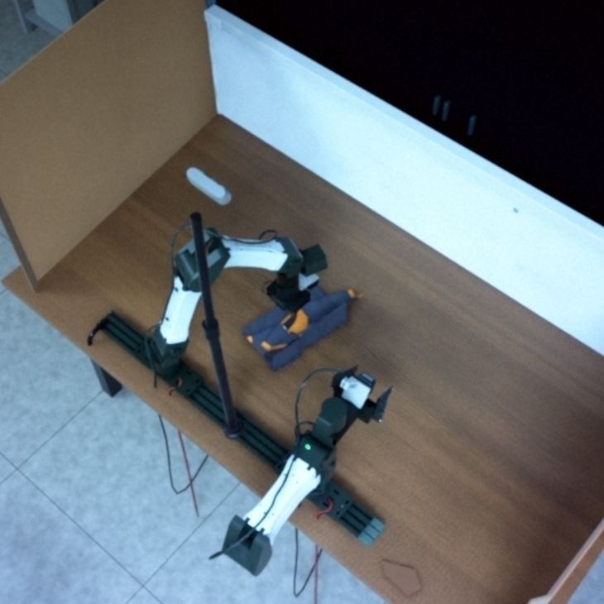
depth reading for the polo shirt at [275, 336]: 7.8 ft
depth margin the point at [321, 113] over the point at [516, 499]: 1.2 ft
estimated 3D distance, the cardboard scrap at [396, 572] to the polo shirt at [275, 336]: 2.2 ft
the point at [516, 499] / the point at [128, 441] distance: 4.7 ft
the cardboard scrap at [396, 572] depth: 6.8 ft
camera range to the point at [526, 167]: 7.4 ft
